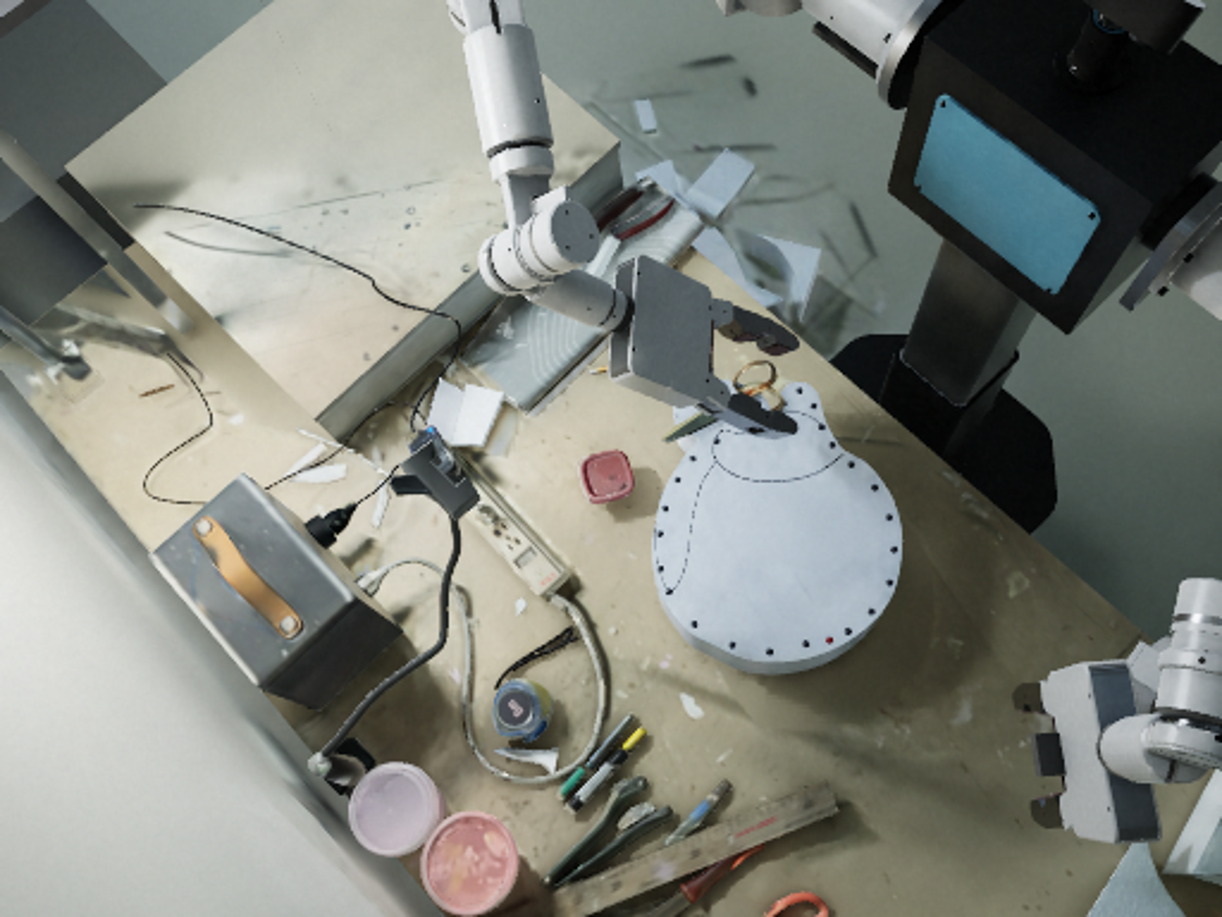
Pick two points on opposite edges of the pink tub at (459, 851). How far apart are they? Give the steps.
Physical size ≈ 12.0 cm
Edges: (420, 864), (517, 864)
Apparent size = 517 - 420 = 97 px
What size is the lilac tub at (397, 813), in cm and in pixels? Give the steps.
Physical size ≈ 11.3 cm
Edges: (360, 843), (428, 776)
Apparent size = √((428 - 360)² + (843 - 776)²) = 95 px
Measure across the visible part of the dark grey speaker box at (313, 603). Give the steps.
Physical size ≈ 30.5 cm
Edges: (217, 494), (368, 666)
Apparent size = √((368 - 217)² + (666 - 494)²) = 229 px
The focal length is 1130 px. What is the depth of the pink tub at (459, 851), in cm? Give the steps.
Depth = focal length · physical size / apparent size = 1130 · 12.0 / 97 = 139.8 cm
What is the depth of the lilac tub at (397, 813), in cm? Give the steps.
Depth = focal length · physical size / apparent size = 1130 · 11.3 / 95 = 134.4 cm
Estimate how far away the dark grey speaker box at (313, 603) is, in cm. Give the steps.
Depth = focal length · physical size / apparent size = 1130 · 30.5 / 229 = 150.5 cm
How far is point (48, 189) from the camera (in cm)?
139.9
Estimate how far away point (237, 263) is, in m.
1.66
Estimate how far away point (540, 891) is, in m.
1.45
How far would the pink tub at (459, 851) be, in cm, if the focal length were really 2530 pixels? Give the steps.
Depth = focal length · physical size / apparent size = 2530 · 12.0 / 97 = 313.0 cm
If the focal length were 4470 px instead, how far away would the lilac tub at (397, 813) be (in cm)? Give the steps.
Depth = focal length · physical size / apparent size = 4470 · 11.3 / 95 = 531.7 cm
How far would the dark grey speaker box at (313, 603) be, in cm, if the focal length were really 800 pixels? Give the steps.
Depth = focal length · physical size / apparent size = 800 · 30.5 / 229 = 106.6 cm
